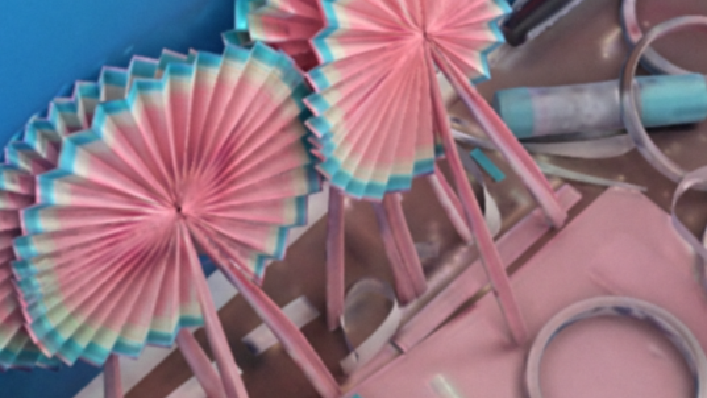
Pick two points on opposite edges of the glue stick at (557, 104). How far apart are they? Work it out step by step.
Physical size ≈ 2.4 cm
Edge pixels: (556, 87), (560, 132)
Size in pixels = √((560 - 556)² + (132 - 87)²) = 45 px
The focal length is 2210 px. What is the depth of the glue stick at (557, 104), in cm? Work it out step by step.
Distance = focal length · physical size / size in pixels = 2210 · 2.4 / 45 = 117.9 cm
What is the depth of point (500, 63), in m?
1.165
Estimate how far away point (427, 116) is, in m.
0.962
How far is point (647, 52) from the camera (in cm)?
115.9
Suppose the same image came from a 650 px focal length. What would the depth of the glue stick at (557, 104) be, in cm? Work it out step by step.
Distance = focal length · physical size / size in pixels = 650 · 2.4 / 45 = 34.7 cm
